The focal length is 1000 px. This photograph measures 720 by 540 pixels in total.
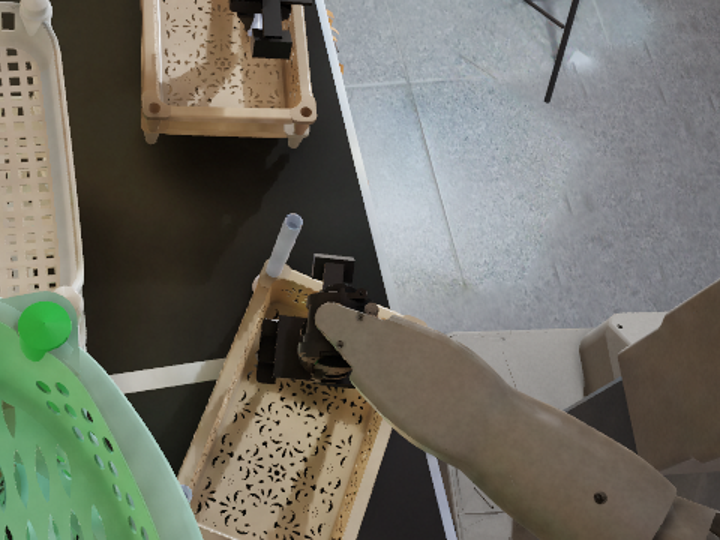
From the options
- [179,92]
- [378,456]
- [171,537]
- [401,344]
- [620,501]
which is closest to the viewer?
[171,537]

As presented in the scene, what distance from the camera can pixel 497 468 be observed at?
2.706 feet

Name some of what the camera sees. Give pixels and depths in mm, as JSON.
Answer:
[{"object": "beige basket", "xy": [296, 431], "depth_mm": 1107}, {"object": "stacked beige baskets", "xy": [228, 110], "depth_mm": 1136}, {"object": "white pole", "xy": [293, 219], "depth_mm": 1009}, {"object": "green corner rack", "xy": [2, 360], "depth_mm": 584}]

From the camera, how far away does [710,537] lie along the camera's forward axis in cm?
81.0

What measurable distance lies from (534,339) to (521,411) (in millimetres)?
954

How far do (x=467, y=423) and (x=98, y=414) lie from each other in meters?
0.365

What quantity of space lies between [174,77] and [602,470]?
692mm

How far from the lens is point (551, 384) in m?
1.746

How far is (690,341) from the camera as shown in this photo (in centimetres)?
115.8

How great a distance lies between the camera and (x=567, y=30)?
7.073 feet

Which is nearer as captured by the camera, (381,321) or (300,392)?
(381,321)

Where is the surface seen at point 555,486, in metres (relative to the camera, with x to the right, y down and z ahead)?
(0.157, 0.174, 0.805)

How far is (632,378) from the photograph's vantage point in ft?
4.214

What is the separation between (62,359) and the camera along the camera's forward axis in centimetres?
55.4

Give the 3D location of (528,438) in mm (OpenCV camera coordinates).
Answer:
(138, 138, 820)

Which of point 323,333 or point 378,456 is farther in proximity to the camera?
point 378,456

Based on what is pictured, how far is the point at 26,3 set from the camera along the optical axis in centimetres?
80.8

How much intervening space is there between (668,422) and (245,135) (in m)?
0.612
